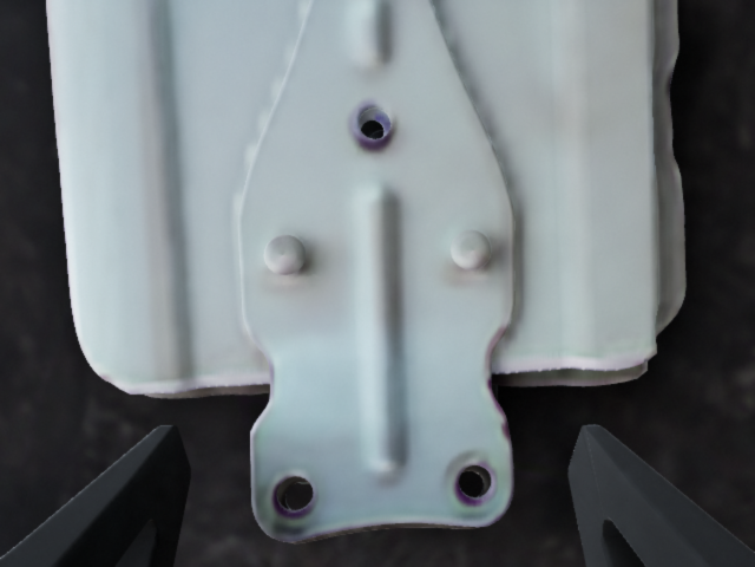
**Question:** Find the left/right offset of the surface at (585,345) relative to the tips of the gripper. Round it.
**Answer:** Right by 4 centimeters

**Question:** How far ahead along the tool axis is the surface at (175,249) from the TCP? Round it.
**Answer:** About 2 centimeters

**Question:** Determine the left-right offset of the surface at (0,404) from the fingertips. Round it.
**Answer:** Left by 9 centimeters

**Question:** Where does the surface at (175,249) sit, left or right, with respect to the gripper?
**Answer:** Left

